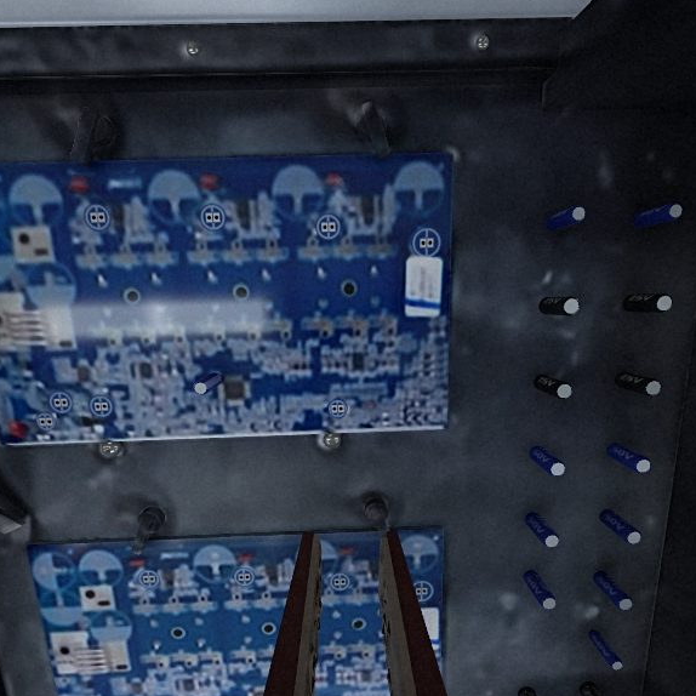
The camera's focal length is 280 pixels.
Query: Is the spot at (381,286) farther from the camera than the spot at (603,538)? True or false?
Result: False.
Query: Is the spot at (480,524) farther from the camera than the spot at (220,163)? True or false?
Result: True.
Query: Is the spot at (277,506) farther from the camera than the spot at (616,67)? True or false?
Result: True.
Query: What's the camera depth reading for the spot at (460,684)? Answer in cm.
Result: Approximately 12.8 centimeters.
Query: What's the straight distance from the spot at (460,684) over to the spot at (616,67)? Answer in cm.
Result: Approximately 22.9 centimeters.
